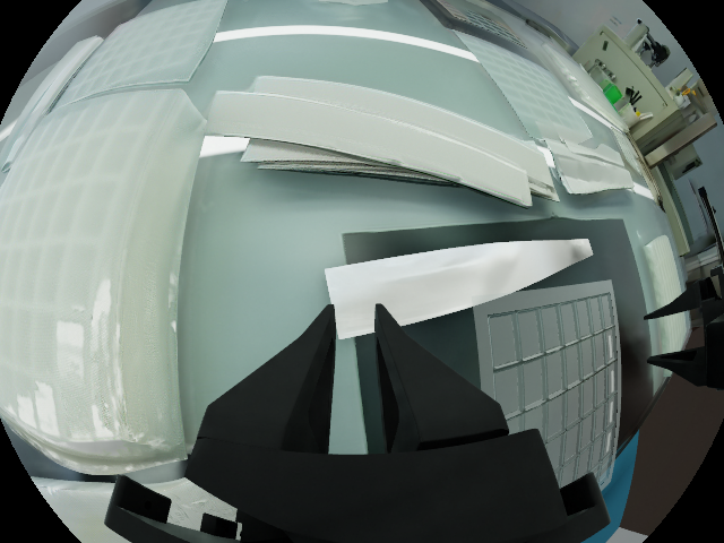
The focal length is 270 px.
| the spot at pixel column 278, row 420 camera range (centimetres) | 4.4 |
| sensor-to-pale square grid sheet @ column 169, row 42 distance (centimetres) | 18.7 |
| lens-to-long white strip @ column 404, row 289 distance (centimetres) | 16.9 |
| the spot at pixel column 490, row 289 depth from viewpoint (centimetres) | 18.4 |
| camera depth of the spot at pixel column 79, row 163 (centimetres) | 10.2 |
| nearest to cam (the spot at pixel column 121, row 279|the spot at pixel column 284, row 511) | spot at pixel column 284, row 511 |
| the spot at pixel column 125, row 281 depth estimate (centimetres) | 10.3 |
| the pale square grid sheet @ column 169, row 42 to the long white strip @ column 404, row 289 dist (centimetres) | 40.5 |
